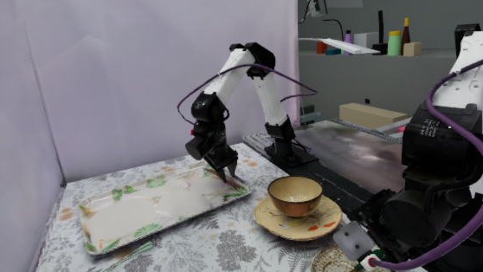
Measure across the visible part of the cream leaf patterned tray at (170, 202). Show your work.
Physical span ~ 45.8 cm
Edge pixels: (82, 229), (239, 177)
Apparent span = sqrt((239 - 82)**2 + (229 - 177)**2) = 165 px
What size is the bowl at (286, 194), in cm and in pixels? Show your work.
Physical span ~ 12.6 cm
Edge pixels: (267, 189), (319, 202)
Apparent span = sqrt((319 - 267)**2 + (202 - 189)**2) = 54 px
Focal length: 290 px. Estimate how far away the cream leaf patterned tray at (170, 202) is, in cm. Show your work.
Depth = focal length * physical span / apparent span = 290 * 45.8 / 165 = 80.5 cm
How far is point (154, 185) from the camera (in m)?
0.97
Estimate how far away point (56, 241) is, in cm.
74.0
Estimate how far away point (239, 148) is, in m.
1.23
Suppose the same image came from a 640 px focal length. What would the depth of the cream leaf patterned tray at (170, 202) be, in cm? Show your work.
Depth = focal length * physical span / apparent span = 640 * 45.8 / 165 = 177.6 cm
